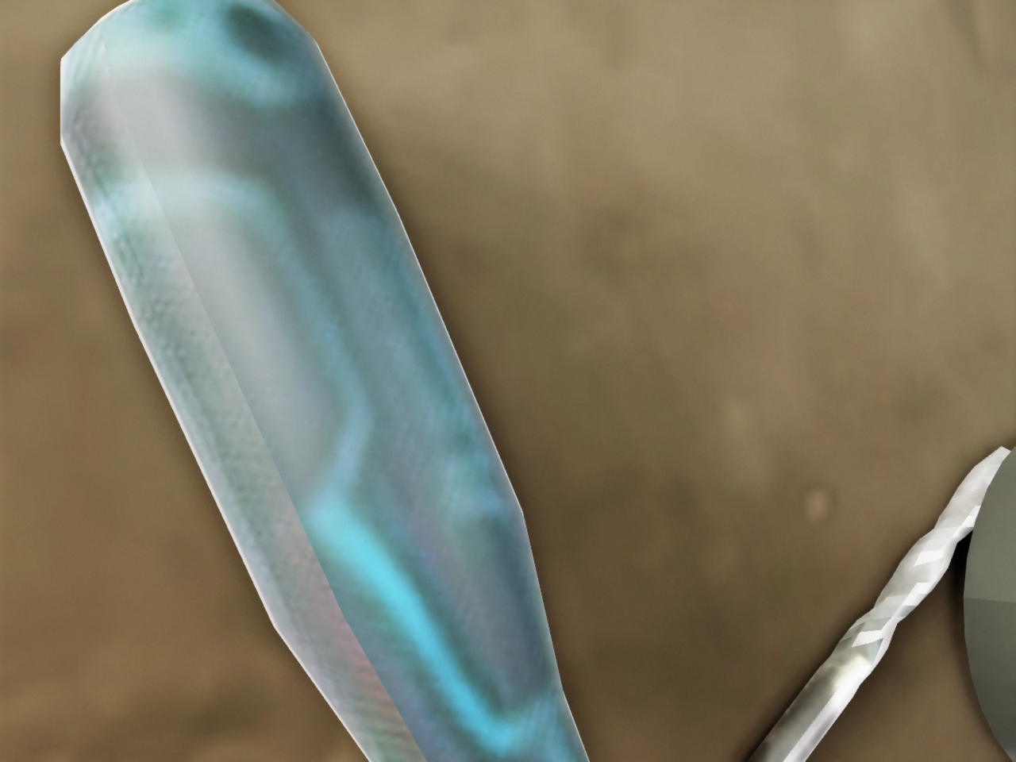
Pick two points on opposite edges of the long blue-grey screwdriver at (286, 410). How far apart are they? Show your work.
True size ≈ 2.8 cm
Endpoints: (192, 450), (452, 342)
Size in pixels = √((452 − 192)² + (450 − 342)²) = 282 px
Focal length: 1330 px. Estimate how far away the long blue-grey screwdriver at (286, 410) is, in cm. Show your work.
Depth = focal length × true size ÷ size in pixels = 1330 × 2.8 ÷ 282 = 13.2 cm
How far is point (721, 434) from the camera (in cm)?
18.3
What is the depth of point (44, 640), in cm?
13.7
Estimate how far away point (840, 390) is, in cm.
19.5
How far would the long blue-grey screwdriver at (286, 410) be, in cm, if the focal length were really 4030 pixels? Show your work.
Depth = focal length × true size ÷ size in pixels = 4030 × 2.8 ÷ 282 = 40.0 cm
